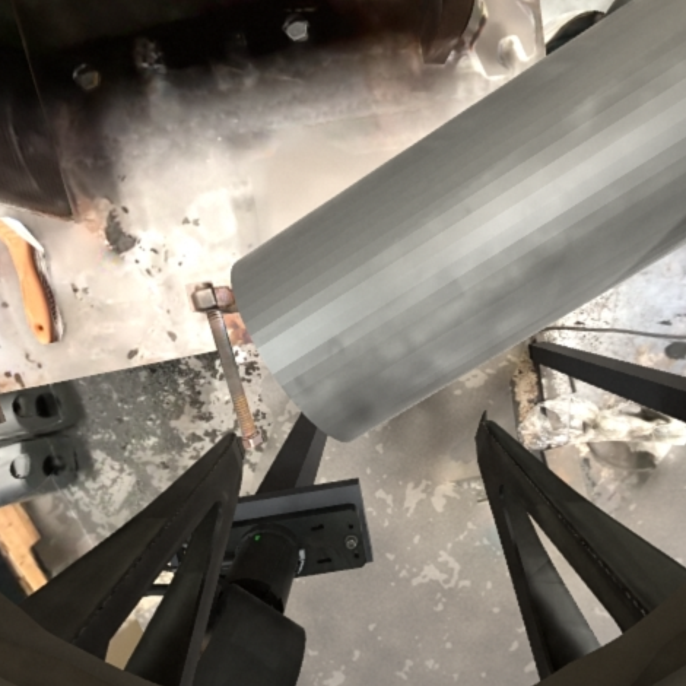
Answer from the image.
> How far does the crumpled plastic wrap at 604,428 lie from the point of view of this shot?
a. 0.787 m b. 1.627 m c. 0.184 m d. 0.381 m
a.
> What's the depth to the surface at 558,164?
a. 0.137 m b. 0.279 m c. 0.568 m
a.
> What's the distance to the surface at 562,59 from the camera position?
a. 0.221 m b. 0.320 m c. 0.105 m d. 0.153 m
d.
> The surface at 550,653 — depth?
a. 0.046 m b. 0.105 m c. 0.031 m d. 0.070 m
d.
